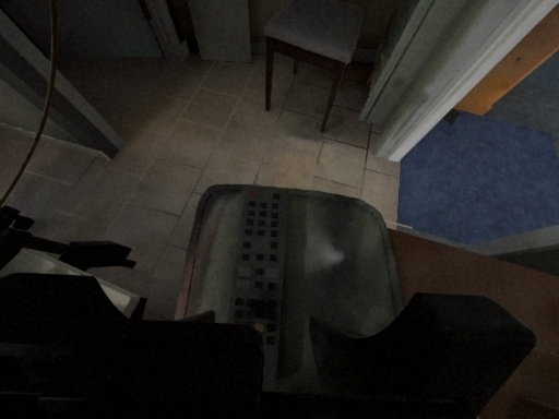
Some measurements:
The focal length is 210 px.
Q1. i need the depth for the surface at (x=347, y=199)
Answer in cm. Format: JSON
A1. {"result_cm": 24.2}

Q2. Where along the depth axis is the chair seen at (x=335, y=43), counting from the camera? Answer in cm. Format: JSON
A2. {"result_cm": 99.3}

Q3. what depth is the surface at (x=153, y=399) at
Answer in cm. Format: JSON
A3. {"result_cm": 2.8}

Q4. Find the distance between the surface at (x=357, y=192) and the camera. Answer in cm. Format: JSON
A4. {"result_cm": 125.4}

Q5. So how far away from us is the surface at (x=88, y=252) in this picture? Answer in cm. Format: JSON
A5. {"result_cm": 38.2}

